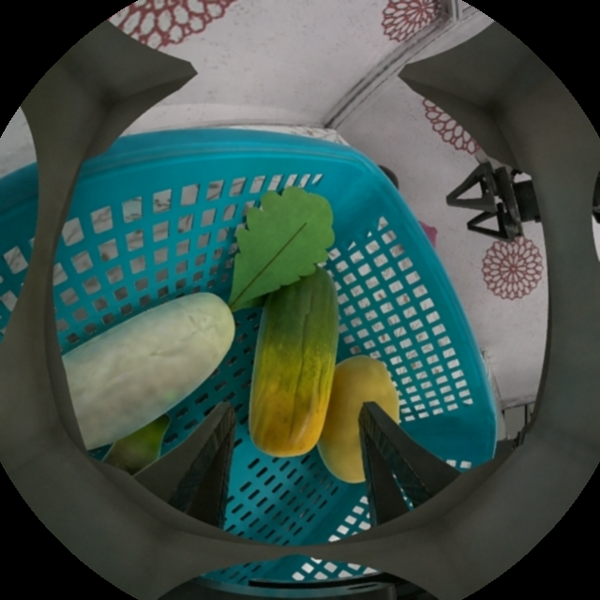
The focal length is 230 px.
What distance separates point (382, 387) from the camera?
0.138m

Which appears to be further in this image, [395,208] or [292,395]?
[395,208]

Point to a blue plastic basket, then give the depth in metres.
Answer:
[103,181], 0.041 metres

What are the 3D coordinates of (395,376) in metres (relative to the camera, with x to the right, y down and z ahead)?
(0.077, 0.062, 0.173)

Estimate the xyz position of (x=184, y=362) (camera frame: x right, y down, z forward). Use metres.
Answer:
(-0.047, 0.025, 0.086)

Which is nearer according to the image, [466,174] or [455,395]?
[455,395]

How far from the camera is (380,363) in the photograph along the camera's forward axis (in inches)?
6.22

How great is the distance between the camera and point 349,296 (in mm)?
173

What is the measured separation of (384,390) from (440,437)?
0.313 ft

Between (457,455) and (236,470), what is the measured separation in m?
0.172

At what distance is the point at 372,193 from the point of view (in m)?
0.138

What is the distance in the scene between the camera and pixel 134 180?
0.049m

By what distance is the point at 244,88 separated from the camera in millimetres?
228

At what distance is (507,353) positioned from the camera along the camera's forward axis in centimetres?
49.3

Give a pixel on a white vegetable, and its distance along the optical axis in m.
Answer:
(144, 346), 0.075 m

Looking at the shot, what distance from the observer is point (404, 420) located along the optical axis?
181mm

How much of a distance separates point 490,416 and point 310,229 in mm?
206

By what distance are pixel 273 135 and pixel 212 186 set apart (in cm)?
13.6

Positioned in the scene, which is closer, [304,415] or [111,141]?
[111,141]
